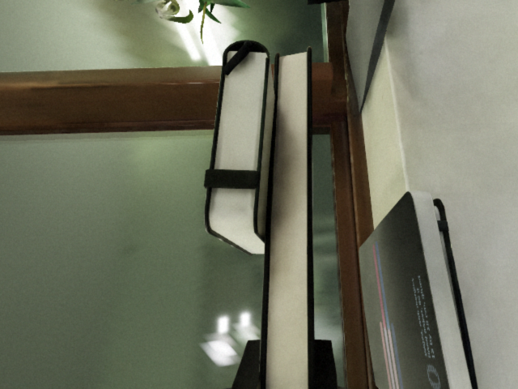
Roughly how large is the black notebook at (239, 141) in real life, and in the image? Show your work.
Real span ~ 7.7 cm
Endpoints: (232, 246), (246, 39)
Apparent span = sqrt((246 - 232)**2 + (246 - 39)**2) = 207 px
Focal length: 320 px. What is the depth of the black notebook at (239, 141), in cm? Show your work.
Distance = focal length * real span / apparent span = 320 * 7.7 / 207 = 11.9 cm
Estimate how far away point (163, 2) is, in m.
0.45
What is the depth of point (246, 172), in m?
0.10
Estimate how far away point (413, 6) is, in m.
0.34
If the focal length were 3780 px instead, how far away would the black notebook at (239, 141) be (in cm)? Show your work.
Distance = focal length * real span / apparent span = 3780 * 7.7 / 207 = 140.6 cm
